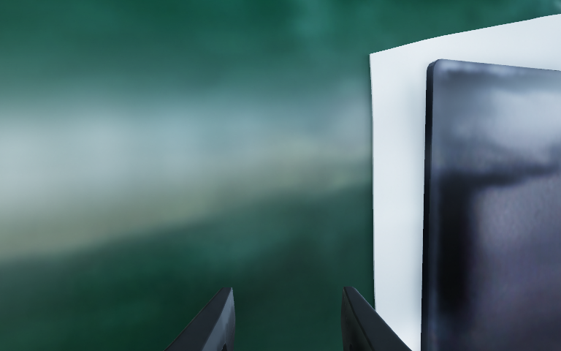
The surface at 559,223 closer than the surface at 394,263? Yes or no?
no
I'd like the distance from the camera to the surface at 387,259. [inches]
7.9 in
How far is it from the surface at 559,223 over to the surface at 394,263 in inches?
5.3 in
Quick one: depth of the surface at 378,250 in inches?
7.8 in
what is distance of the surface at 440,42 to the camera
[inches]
8.4 in
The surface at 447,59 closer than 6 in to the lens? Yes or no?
no
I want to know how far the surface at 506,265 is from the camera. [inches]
9.0 in
